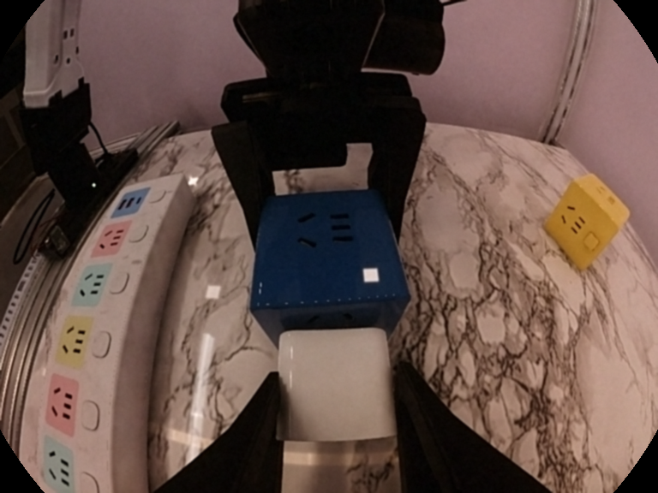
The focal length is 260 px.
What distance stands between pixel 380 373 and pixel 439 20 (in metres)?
0.232

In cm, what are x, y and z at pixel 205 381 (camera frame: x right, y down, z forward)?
(-6.9, 7.5, 11.9)

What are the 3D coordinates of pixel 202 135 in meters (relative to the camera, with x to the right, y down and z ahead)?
(-0.179, -0.158, 0.316)

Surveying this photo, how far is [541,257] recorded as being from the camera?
0.166 metres

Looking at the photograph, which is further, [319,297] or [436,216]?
[436,216]

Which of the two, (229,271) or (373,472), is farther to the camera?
(229,271)

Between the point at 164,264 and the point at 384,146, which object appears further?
the point at 164,264

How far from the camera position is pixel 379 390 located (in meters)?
0.079

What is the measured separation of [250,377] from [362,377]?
72 millimetres

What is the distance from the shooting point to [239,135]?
0.108 metres

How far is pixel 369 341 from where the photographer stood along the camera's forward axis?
0.091 meters

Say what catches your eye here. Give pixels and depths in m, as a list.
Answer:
- blue cube plug (300, 288): 0.089 m
- white plug adapter (336, 399): 0.077 m
- white power strip (114, 354): 0.095 m
- yellow plug adapter (592, 213): 0.130 m

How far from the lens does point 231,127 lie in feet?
0.352

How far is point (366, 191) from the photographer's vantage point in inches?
4.77

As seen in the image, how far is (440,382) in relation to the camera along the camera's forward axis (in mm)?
117

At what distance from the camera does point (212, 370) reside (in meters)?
0.124

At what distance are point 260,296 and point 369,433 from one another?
0.197 ft

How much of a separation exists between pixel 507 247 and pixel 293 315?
0.177 m
